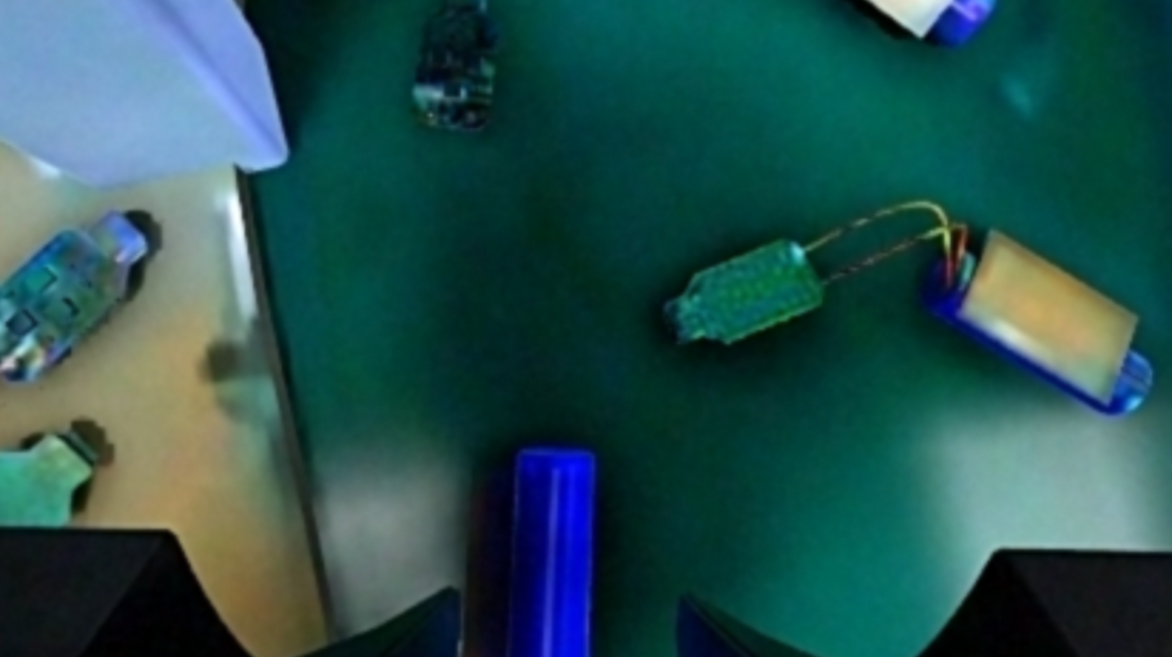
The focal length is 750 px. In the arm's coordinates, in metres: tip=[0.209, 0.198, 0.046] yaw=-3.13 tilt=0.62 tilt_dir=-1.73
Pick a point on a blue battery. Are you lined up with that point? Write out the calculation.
Blue battery: at (521, 601)
Spot straight below the gripper: (558, 577)
Error right in the image ~ -0.007 m
Error up in the image ~ -0.006 m
Image right, in the arm's axes = (cos(yaw), sin(yaw)) = (cos(-3.13), sin(-3.13)) = (-1.000, -0.012)
Image up, in the arm's axes = (-sin(yaw), cos(yaw)) = (0.012, -1.000)
Move = error right * image right + error up * image up = -0.007 * (-1.000, -0.012) + (-0.006) * (0.012, -1.000) = (0.007, 0.006) m
Target = tip + move = (0.209, 0.198) + (0.007, 0.006) = (0.216, 0.204) m
Distance to move = sqrt(0.007**2 + 0.006**2) = 0.009 m
Lined up (within 0.02 m)? 0.009 < 0.02, so yes
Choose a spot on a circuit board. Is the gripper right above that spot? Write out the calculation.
Circuit board: at (473, 44)
Spot straight below the gripper: (558, 577)
Error right in the image ~ -0.024 m
Error up in the image ~ 0.133 m
Image right, in the arm's axes = (cos(yaw), sin(yaw)) = (cos(-3.13), sin(-3.13)) = (-1.000, -0.012)
Image up, in the arm's axes = (-sin(yaw), cos(yaw)) = (0.012, -1.000)
Move = error right * image right + error up * image up = -0.024 * (-1.000, -0.012) + 0.133 * (0.012, -1.000) = (0.026, -0.133) m
Target = tip + move = (0.209, 0.198) + (0.026, -0.133) = (0.235, 0.065) m
Distance to move = sqrt(0.026**2 + (-0.133)**2) = 0.136 m
Lined up (within 0.02 m)? 0.136 >= 0.02, so no
